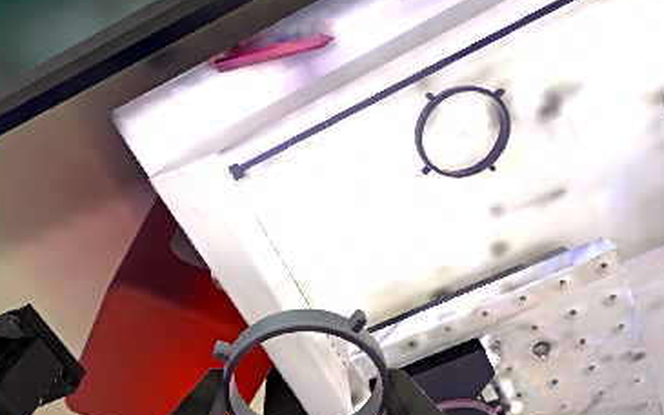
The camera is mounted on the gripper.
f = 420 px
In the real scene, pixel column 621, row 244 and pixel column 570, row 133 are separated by 7.9 centimeters, point to point.
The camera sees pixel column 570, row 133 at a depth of 23.1 centimeters.
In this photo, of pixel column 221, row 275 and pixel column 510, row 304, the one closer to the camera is pixel column 510, row 304.
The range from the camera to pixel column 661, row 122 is 23.4 centimeters.
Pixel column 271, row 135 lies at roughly 21.6 centimeters from the camera.
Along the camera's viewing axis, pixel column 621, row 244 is 25.9 centimeters out.
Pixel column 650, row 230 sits 25.7 centimeters from the camera.
